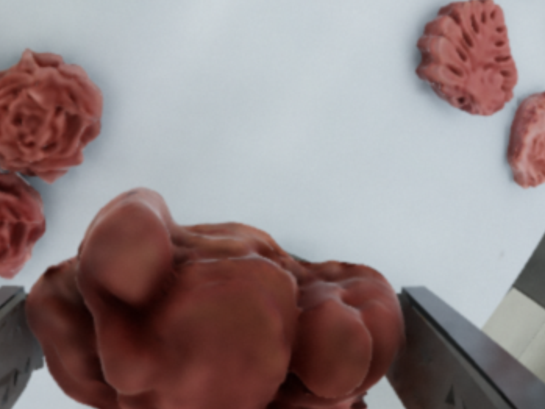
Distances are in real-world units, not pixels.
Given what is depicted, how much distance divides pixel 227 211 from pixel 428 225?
112mm

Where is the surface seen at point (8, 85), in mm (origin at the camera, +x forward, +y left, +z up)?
(126, 87, 44)

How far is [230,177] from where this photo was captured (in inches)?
7.18

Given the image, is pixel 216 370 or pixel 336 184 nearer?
pixel 216 370

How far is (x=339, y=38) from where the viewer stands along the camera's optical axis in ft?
0.59

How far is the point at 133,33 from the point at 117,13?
10 millimetres

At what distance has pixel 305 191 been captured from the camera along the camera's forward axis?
19.6 centimetres

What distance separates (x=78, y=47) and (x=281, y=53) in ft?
0.26

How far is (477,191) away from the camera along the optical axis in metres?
0.23

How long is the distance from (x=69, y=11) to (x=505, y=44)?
0.19 meters

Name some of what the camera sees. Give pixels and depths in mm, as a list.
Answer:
- pink peony [533,141]: 214 mm

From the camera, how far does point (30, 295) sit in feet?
0.19

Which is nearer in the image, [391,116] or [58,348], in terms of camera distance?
[58,348]

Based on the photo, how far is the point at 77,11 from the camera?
0.14 metres

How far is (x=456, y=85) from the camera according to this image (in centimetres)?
18.0

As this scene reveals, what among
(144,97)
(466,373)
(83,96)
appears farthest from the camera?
(144,97)

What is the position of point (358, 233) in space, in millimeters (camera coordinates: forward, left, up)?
(213, -43, -14)

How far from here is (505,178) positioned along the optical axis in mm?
237
